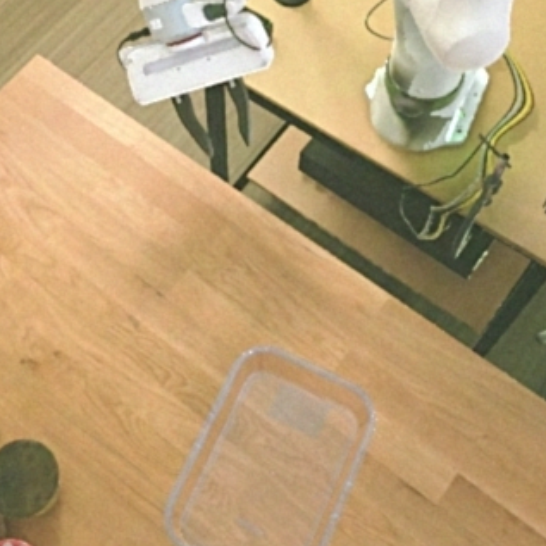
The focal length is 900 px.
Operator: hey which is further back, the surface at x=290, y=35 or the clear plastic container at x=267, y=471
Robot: The surface at x=290, y=35
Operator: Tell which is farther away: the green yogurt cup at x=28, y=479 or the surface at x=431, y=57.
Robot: The surface at x=431, y=57
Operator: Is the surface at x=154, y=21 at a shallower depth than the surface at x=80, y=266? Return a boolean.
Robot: True
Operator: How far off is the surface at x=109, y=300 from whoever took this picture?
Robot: Roughly 1.29 metres
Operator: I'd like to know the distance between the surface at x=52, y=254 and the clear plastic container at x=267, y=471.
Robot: Roughly 0.44 metres
